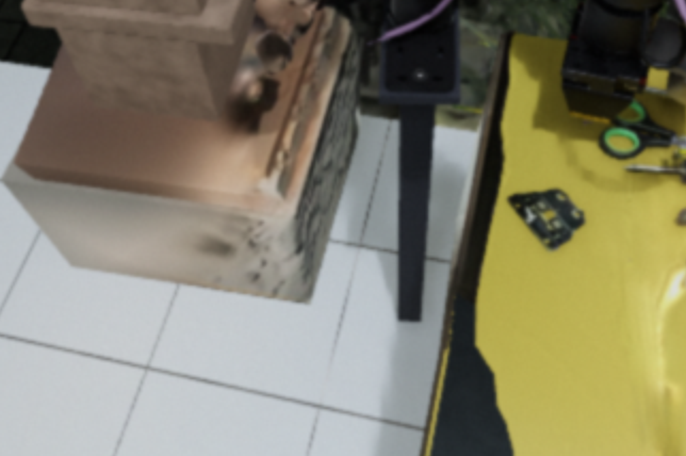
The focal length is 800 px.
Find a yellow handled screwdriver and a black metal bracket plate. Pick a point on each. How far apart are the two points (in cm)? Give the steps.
Yellow handled screwdriver: pixel (680, 154), depth ≈ 71.9 cm
Black metal bracket plate: pixel (527, 201), depth ≈ 71.7 cm
Offset across the image ≈ 14.5 cm
Depth offset = 71.9 - 71.7 = 0.2 cm
Total distance = sqrt(offset across the image^2 + depth offset^2) = sqrt(14.5^2 + 0.2^2) = 14.5 cm
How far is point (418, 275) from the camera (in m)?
1.280
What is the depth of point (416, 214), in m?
1.124
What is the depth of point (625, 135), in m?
0.749
